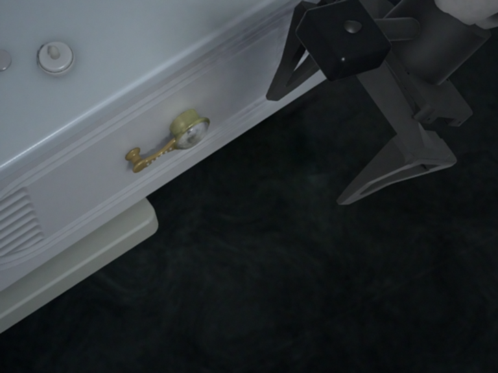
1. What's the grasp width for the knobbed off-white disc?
Approximately 0.030 meters
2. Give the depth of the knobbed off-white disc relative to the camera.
Approximately 1.043 meters
